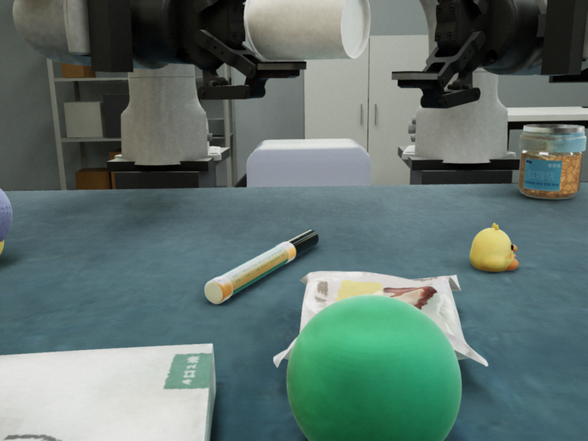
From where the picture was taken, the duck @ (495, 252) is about 410 millimetres away.
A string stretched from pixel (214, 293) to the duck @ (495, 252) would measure 203 millimetres.
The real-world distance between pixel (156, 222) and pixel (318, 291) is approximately 320 millimetres.
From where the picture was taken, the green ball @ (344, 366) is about 183 millimetres away.
